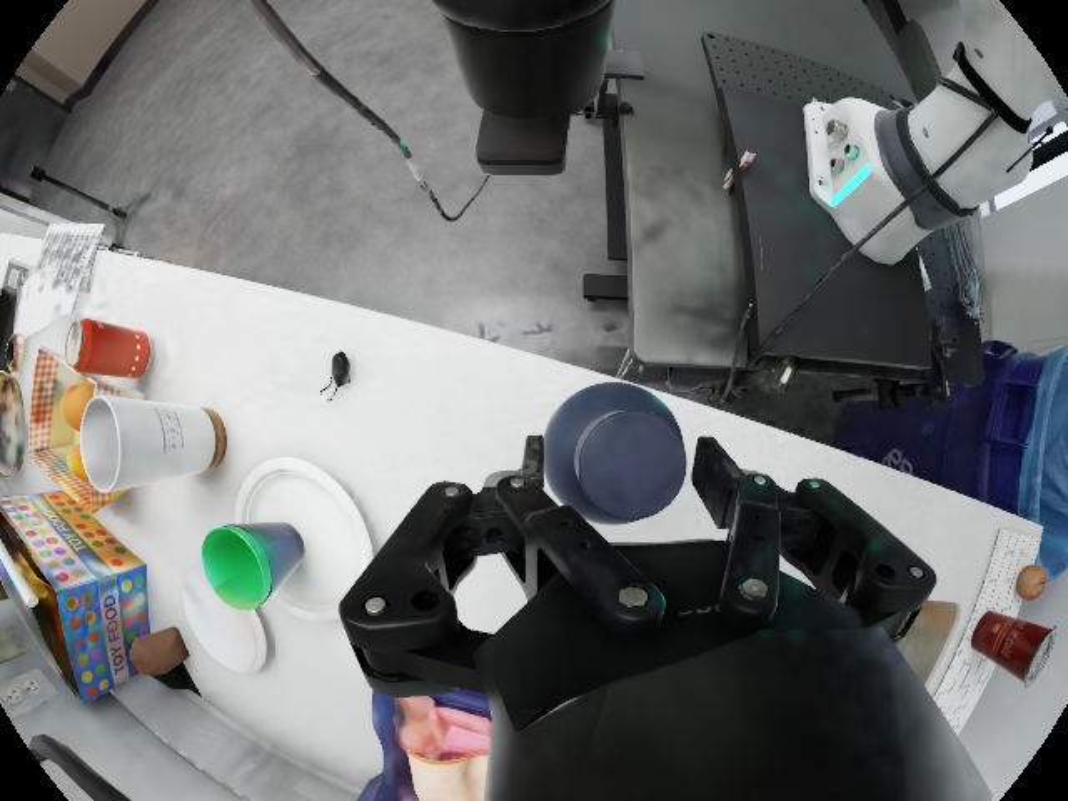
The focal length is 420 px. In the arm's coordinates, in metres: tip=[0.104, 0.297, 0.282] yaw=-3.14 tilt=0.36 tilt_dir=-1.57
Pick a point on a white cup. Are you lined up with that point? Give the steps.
White cup: pixel (176, 433)
Spot straight below the gripper: (583, 433)
Gap right in the image ~ -0.384 m
Gap up in the image ~ -0.013 m
Image right, in the arm's axes = (cos(yaw), sin(yaw)) = (cos(-3.14), sin(-3.14)) = (-1.000, -0.002)
Image up, in the arm's axes = (-sin(yaw), cos(yaw)) = (0.002, -1.000)
Move = gap right * image right + gap up * image up = -0.384 * (-1.000, -0.002) + (-0.013) * (0.002, -1.000) = (0.384, 0.014) m
New position = tip + move = (0.104, 0.297) + (0.384, 0.014) = (0.488, 0.311) m
Length of the move = sqrt(0.384**2 + 0.014**2) = 0.384 m
Lined up (within 0.02 m)? 0.384 >= 0.02, so no
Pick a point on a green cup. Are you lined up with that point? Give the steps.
Green cup: pixel (247, 579)
Spot straight below the gripper: (583, 433)
Gap right in the image ~ -0.320 m
Gap up in the image ~ -0.156 m
Image right, in the arm's axes = (cos(yaw), sin(yaw)) = (cos(-3.14), sin(-3.14)) = (-1.000, -0.002)
Image up, in the arm's axes = (-sin(yaw), cos(yaw)) = (0.002, -1.000)
Move = gap right * image right + gap up * image up = -0.320 * (-1.000, -0.002) + (-0.156) * (0.002, -1.000) = (0.320, 0.157) m
New position = tip + move = (0.104, 0.297) + (0.320, 0.157) = (0.424, 0.454) m
Length of the move = sqrt(0.320**2 + 0.157**2) = 0.356 m
Lined up (within 0.02 m)? 0.356 >= 0.02, so no
